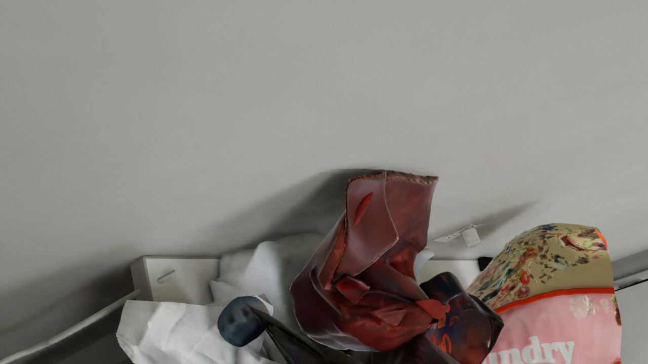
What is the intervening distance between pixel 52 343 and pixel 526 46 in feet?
2.34

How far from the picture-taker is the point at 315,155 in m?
0.62

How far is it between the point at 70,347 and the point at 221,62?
964 millimetres

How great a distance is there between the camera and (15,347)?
1.03m

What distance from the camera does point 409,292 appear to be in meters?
0.74

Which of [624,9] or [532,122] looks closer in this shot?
[624,9]

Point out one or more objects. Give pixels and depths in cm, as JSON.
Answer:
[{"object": "dark red bag", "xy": [358, 301], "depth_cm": 68.4}]

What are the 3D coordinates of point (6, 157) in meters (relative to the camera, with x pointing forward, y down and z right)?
(0.445, -0.019, -0.248)

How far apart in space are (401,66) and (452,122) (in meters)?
0.17

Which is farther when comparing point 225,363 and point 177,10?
point 225,363

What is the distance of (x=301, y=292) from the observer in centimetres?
75.6

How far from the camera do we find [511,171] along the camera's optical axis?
899 mm

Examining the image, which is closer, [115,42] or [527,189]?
[115,42]

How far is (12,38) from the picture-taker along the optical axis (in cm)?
33.1

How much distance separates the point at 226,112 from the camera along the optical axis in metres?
0.48

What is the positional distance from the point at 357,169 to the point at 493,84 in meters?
0.19

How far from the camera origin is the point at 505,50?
520 millimetres

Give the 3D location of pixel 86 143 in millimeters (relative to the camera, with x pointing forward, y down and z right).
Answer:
(460, -31, -192)
